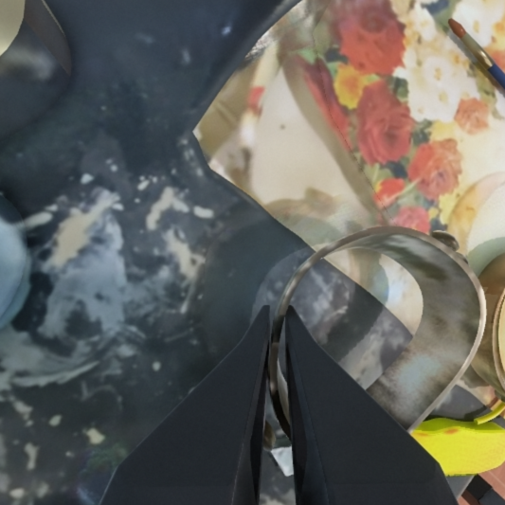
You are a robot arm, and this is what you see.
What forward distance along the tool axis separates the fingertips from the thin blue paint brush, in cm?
About 12.0 cm.
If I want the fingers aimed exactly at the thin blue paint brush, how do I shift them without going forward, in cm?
Right 11.9 cm / up 12.3 cm.
